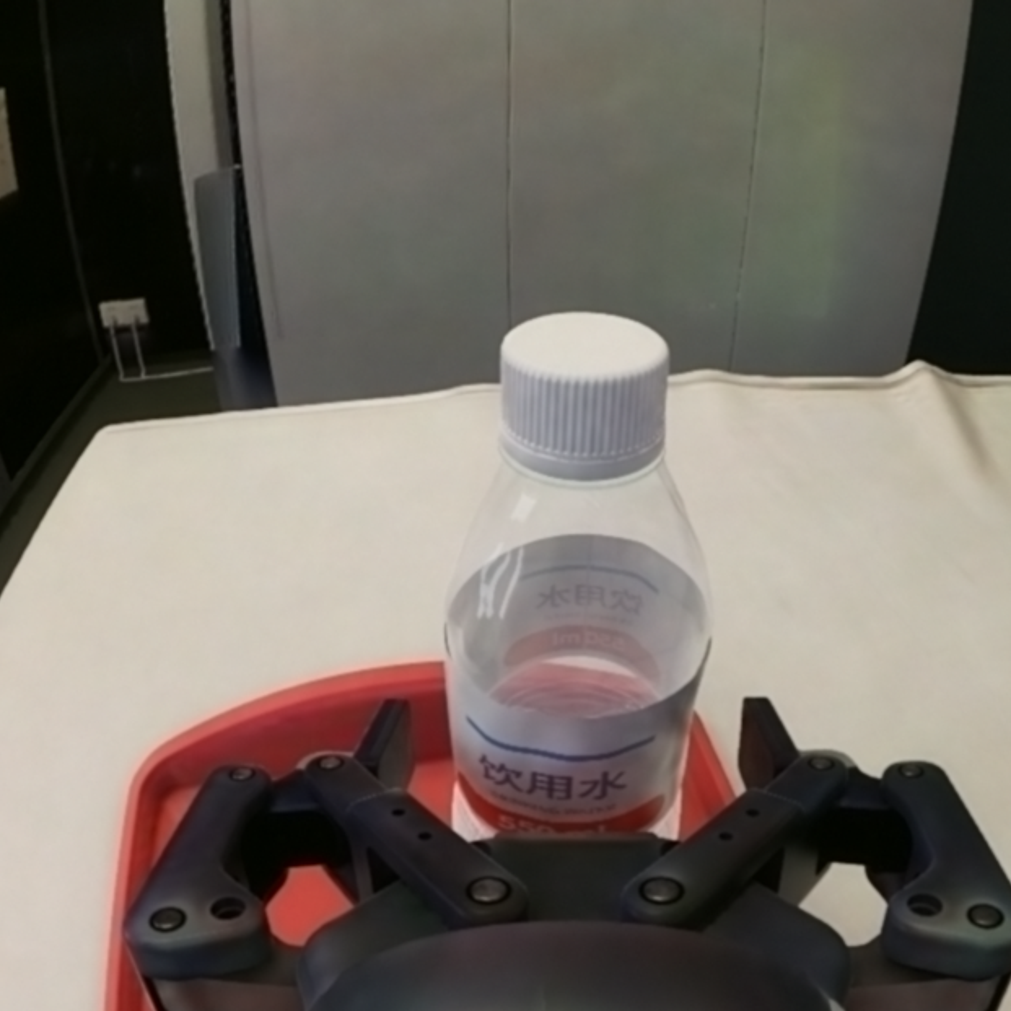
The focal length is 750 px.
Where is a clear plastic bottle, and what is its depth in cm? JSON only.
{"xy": [604, 684], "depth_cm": 14.0}
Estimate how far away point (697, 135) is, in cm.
107.2
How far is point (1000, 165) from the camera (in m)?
1.015
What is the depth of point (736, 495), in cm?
49.9
